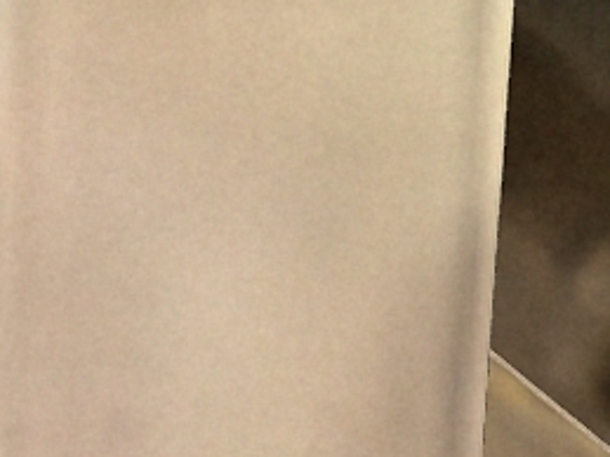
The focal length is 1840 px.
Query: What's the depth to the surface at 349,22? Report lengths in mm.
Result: 142
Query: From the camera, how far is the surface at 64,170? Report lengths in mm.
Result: 142
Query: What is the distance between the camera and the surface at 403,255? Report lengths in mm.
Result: 144
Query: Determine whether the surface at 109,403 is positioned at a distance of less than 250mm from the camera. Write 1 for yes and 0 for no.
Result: 1
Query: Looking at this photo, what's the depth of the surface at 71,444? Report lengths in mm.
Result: 144
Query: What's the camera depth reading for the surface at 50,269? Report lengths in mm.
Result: 143
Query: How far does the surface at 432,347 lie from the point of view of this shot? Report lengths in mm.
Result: 144
